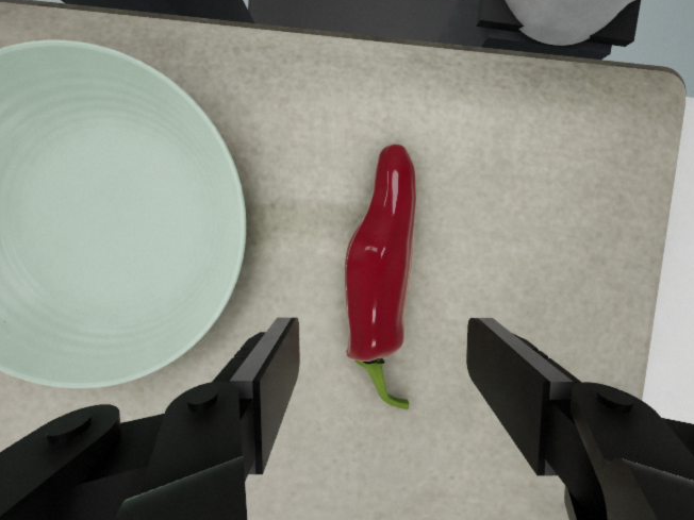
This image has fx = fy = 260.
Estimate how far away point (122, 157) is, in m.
0.173
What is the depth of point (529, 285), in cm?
19.0
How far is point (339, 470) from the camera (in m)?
0.195
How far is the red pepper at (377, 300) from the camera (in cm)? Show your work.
Physical span: about 15.4 cm
Edges: (375, 387), (383, 147)
Span in pixels = sqrt((383 - 375)^2 + (387 - 147)^2) = 240 px
Distance = focal length * physical span / span in pixels = 260 * 15.4 / 240 = 16.7 cm
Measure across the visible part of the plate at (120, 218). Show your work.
Physical span: about 19.5 cm
Edges: (96, 44), (96, 388)
Span in pixels = 388 - 44 = 344 px
